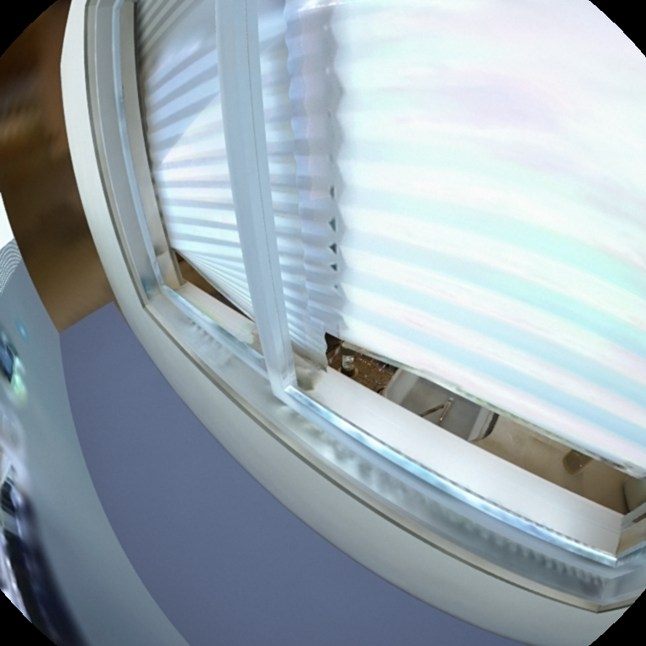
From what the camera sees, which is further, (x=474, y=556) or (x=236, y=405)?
(x=236, y=405)

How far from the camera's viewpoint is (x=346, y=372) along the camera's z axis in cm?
61.1

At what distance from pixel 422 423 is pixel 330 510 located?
0.861 ft

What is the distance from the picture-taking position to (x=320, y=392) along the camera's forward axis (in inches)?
20.57

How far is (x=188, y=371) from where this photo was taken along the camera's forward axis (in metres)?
0.708

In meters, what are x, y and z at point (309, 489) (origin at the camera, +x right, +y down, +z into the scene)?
(-0.025, 0.322, 0.496)

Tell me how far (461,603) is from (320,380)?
2.115 feet

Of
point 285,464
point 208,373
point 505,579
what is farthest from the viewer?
point 208,373

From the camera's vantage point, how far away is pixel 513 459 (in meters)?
0.513

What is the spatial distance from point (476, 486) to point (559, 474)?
0.360 m

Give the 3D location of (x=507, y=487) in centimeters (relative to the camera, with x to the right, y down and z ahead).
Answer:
(28.4, 25.3, 32.9)

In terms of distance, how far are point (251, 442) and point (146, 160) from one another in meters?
0.832

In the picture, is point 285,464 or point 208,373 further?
point 208,373

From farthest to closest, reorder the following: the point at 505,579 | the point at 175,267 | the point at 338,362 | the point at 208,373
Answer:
the point at 338,362, the point at 175,267, the point at 208,373, the point at 505,579

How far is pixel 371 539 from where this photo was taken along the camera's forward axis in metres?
0.444

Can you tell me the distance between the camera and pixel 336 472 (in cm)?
39.4

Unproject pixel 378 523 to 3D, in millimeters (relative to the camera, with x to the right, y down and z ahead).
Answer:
(85, 305, 359)

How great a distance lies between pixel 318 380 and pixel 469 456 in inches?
12.14

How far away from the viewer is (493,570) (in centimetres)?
23.4

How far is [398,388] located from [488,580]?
62.6cm

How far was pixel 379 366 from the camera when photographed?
3.705 feet

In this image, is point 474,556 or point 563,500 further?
point 563,500

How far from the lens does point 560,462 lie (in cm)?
47.2
